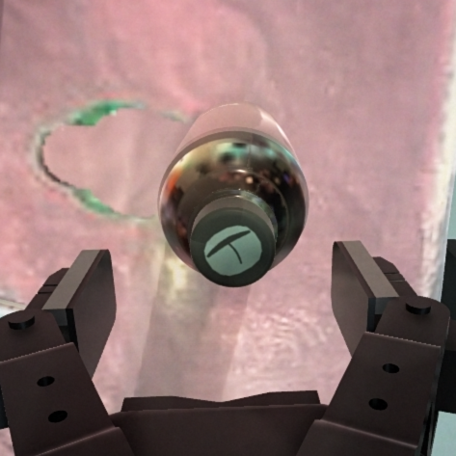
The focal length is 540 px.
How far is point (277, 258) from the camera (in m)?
0.21
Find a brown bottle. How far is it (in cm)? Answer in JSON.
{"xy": [257, 168], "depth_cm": 20.0}
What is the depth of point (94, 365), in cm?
13.0
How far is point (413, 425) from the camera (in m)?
0.07
